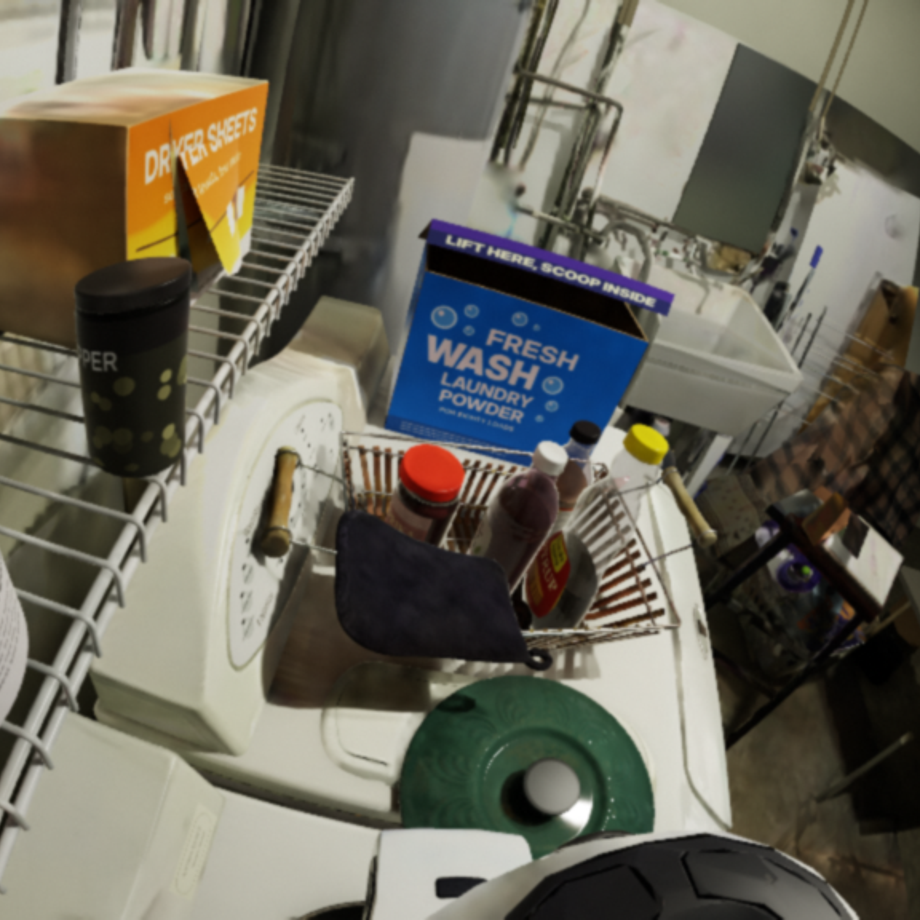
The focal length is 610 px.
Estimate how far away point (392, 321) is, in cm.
128.1
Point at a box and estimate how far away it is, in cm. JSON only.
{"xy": [144, 173], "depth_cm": 25.1}
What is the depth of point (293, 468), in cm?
54.3
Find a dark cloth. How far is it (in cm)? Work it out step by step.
Position in the image: (470, 594)
Edge pixels: (335, 569), (525, 639)
Apparent span = √((525 - 335)² + (639 - 569)²) = 202 px
Real span ≈ 16.7 cm
Distance = focal length × real span / apparent span = 610 × 16.7 / 202 = 50.4 cm
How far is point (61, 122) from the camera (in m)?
0.223
